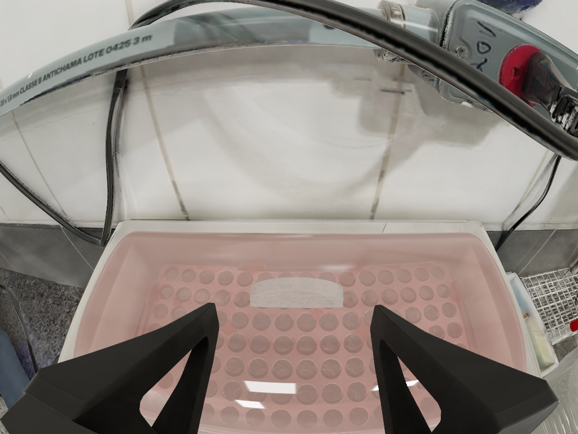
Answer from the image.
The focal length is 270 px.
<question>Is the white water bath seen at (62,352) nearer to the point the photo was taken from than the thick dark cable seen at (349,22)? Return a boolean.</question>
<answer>False</answer>
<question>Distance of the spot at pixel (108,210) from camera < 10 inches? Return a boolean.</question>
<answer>True</answer>
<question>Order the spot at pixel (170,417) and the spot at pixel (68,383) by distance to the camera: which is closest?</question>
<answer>The spot at pixel (68,383)</answer>
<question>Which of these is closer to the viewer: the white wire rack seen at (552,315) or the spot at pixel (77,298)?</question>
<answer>The white wire rack seen at (552,315)</answer>
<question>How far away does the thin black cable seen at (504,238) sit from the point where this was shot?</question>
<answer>Around 8.6 inches</answer>
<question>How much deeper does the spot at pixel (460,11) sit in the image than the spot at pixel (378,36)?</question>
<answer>Around 0.8 inches</answer>
